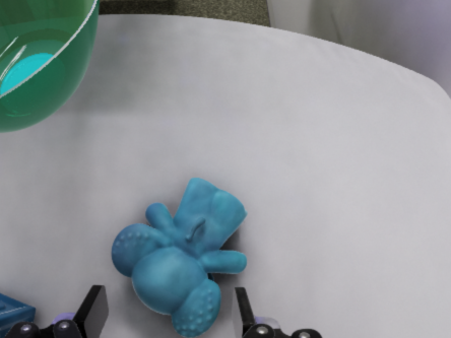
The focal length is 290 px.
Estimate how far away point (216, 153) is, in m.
0.21
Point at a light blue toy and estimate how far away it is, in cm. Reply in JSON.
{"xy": [159, 274], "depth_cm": 15.3}
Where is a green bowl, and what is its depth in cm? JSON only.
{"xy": [42, 15], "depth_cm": 19.2}
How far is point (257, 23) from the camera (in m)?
1.00
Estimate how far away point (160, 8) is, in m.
0.98
